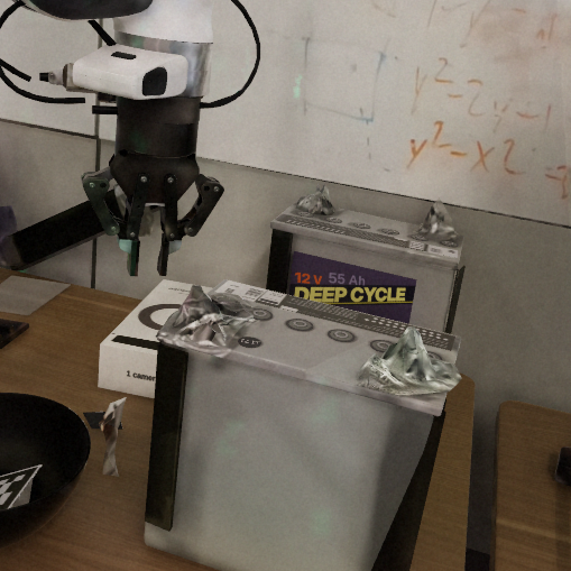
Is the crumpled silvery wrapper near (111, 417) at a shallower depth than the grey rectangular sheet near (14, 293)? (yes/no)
yes
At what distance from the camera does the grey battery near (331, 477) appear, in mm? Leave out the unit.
586
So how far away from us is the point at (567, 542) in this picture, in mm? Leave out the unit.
736
